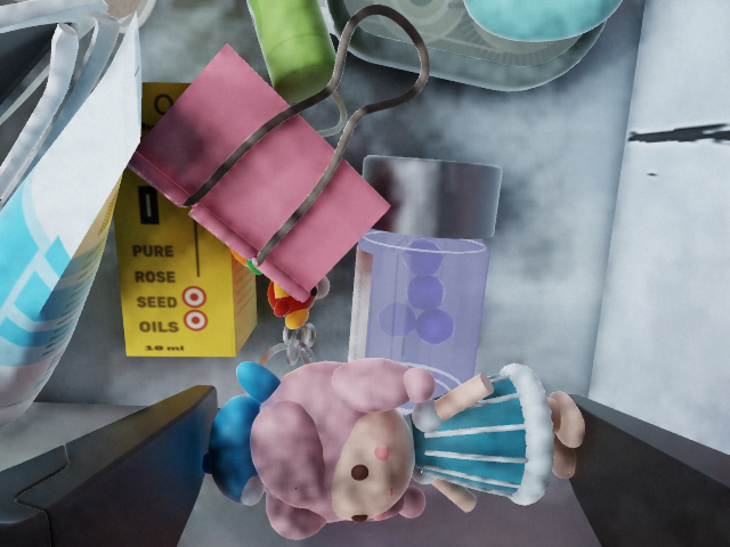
Find the real distance, not the image one, between the pink binder clip seen at 207,135 and the clear jar seen at 452,214.
A. 59 mm B. 109 mm
Answer: A
Find the real distance, not the image one, between the spot at pixel 242,31 and the red animal key ring seen at 284,304.
A. 83 mm B. 138 mm
Answer: A
Find the real distance, not the image one, between the spot at pixel 533,524 and the spot at pixel 607,32.
A. 140 mm B. 71 mm
Answer: A
Find the real distance, not the image one, between the spot at pixel 354,481 and the spot at pixel 229,13.
A. 134 mm B. 75 mm
Answer: A
Find the real distance, not the image one, between the spot at pixel 53,462 and the spot at pixel 136,34.
A. 184 mm B. 127 mm C. 88 mm
Answer: C
What distance separates the spot at pixel 354,481 from the camera?
A. 162 mm B. 84 mm
Answer: B
Looking from the camera, how much further away is the spot at pixel 607,32 than the clear jar seen at 452,214?
A. 26 mm B. 12 mm
Answer: A
Who's farther from the camera here, the red animal key ring seen at 284,304 or the pink binder clip seen at 207,135?
A. the pink binder clip B. the red animal key ring
Answer: B
